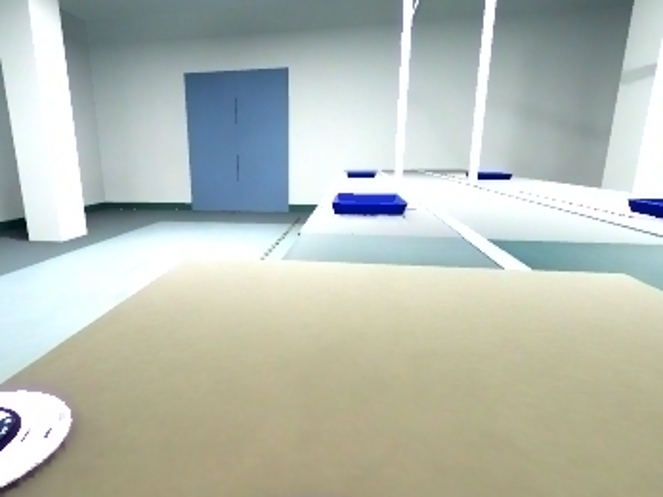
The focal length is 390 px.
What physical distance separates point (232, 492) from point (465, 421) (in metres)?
0.117

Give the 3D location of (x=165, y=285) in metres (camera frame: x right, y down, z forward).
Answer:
(-0.171, 0.039, 0.369)

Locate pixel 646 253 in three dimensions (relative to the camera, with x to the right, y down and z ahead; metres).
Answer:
(0.538, 0.010, 0.767)

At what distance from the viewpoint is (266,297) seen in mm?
352

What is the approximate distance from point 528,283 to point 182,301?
0.338 metres

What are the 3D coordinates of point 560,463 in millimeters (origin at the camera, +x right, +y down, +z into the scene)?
(94, 91, 180)

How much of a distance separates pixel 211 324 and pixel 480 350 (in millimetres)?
192

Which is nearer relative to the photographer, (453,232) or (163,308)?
(163,308)

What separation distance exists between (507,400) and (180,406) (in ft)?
0.567

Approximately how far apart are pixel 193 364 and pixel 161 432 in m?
0.062

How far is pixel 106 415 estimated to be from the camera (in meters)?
0.181

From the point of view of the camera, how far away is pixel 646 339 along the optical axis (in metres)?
0.304

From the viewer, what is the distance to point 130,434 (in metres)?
0.170

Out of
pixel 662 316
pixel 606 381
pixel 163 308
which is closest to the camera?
pixel 606 381

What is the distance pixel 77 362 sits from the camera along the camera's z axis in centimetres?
22.5

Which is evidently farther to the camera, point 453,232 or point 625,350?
point 453,232

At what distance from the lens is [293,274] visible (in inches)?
16.64

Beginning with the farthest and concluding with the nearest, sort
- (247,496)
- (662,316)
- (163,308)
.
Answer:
(662,316)
(163,308)
(247,496)

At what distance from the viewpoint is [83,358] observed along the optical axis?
229 millimetres

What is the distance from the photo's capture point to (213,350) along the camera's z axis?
0.251m

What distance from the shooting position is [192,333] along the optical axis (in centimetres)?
27.3

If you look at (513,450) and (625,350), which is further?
(625,350)

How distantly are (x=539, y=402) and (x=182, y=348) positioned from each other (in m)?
0.211
